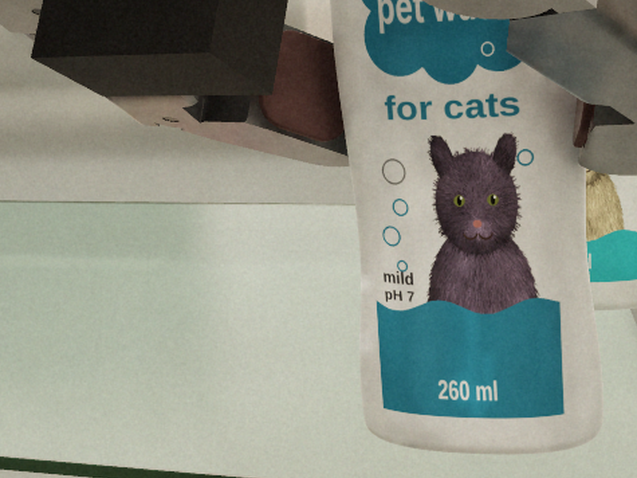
### the camera and the spot at 621,40 less than 43 centimetres apart?
yes

### the camera and the spot at 575,46 less than 13 centimetres apart?
no

### the camera and the spot at 424,86 less than 20 centimetres apart?
no

### the camera and the spot at 413,144 less than 70 centimetres apart?
yes

### the camera and the spot at 407,410 less than 78 centimetres apart?
yes

### the camera and the spot at 470,304 less than 19 centimetres apart?
no

### Depth to the spot at 134,86, please.
23.5 centimetres

### Please give distance of the spot at 470,304 from the spot at 413,144.
4.9 centimetres

